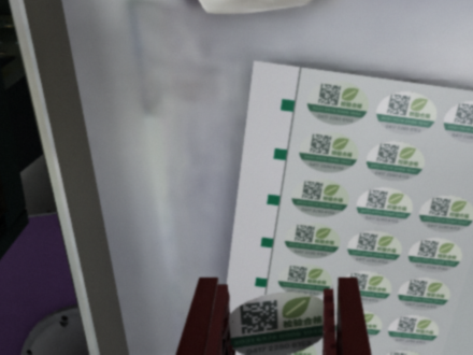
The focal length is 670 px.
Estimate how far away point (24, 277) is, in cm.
93.9
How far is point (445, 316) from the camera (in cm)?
30.2
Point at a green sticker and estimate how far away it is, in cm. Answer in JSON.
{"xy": [445, 211], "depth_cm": 27.6}
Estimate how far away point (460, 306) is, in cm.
29.9
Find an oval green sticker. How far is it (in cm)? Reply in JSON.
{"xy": [402, 119], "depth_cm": 25.7}
